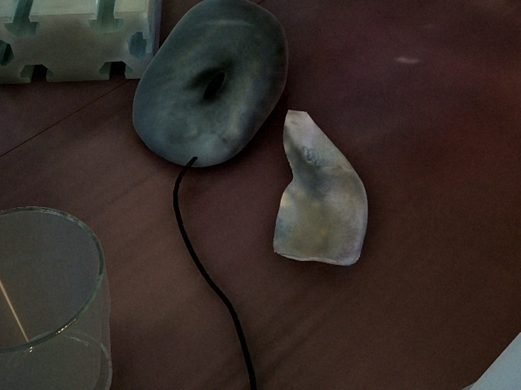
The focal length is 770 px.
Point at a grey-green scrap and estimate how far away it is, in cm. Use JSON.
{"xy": [326, 188], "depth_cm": 32.2}
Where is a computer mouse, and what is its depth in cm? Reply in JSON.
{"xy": [221, 112], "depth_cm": 32.5}
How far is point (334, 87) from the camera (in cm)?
36.8
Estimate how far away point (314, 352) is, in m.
0.271
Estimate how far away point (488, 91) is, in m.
0.364
